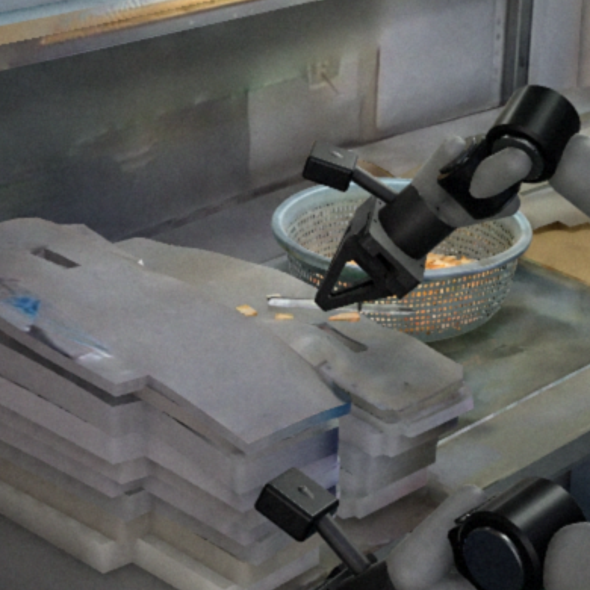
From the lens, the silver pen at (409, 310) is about 1.69 meters away.
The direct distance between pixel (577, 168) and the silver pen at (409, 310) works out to 0.23 meters.
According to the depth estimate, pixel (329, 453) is 1.50 meters from the camera.
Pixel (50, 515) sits 1.60 meters from the camera.
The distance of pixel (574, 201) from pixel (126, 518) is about 0.45 meters.
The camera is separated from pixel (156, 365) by 1.48 meters.
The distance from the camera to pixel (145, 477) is 1.54 meters.
